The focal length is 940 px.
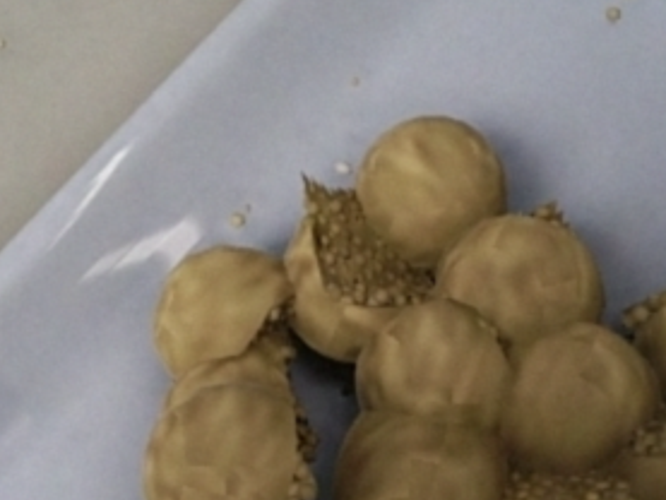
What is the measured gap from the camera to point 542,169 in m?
0.14

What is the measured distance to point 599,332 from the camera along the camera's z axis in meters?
0.11

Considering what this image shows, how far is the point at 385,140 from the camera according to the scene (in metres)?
0.12

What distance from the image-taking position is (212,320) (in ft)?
0.37

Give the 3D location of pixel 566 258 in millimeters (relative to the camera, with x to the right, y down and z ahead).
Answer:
(27, 1, 113)

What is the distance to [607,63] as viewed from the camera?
0.474 feet

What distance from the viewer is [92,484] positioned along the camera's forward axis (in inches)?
4.75

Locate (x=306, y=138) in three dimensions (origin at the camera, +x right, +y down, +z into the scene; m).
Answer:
(-0.004, -0.017, 0.143)

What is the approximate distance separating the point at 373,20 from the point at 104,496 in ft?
0.27

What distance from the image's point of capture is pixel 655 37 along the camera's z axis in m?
0.15

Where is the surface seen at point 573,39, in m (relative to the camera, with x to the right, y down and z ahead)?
(0.036, -0.031, 0.147)

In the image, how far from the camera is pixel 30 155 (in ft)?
0.49

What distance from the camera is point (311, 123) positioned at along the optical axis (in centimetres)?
14.4
